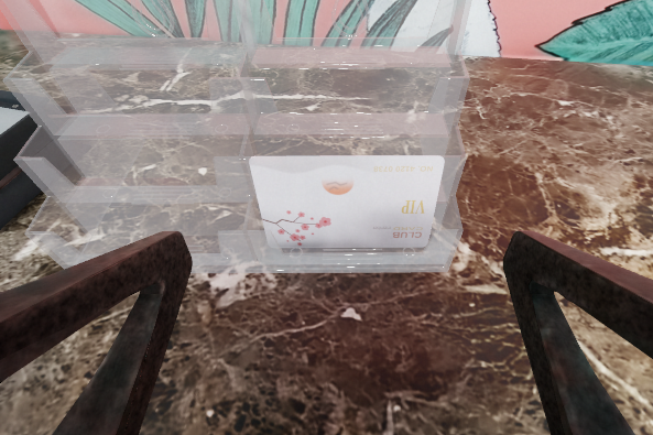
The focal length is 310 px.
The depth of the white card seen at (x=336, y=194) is 5.7 in.
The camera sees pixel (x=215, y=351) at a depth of 5.5 in.
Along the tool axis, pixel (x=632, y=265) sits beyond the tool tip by 2.1 in.
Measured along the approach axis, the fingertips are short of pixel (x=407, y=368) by 0.2 in.
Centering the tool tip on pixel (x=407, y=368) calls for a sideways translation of 1.0 in right.
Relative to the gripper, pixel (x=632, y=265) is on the right.
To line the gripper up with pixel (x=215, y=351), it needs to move 2.4 in left.
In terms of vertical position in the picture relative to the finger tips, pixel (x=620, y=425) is further down.
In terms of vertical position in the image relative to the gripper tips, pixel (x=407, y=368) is further down.
